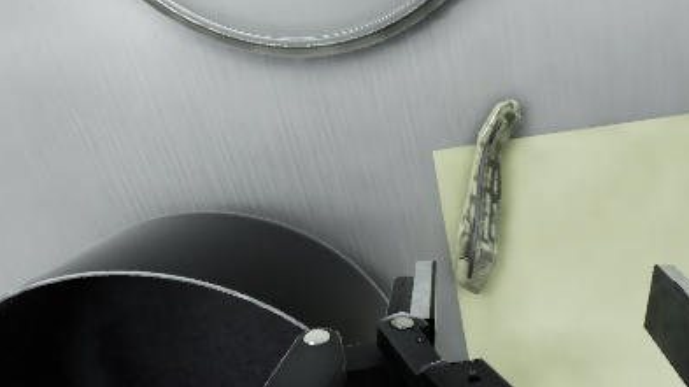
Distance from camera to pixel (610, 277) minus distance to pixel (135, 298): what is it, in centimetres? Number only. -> -6.6
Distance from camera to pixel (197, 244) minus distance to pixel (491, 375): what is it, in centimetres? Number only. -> 17.8
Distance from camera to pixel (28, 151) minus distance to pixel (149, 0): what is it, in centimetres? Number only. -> 5.3
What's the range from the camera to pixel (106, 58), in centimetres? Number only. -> 32.0
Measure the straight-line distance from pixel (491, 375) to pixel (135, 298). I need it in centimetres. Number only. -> 31.9
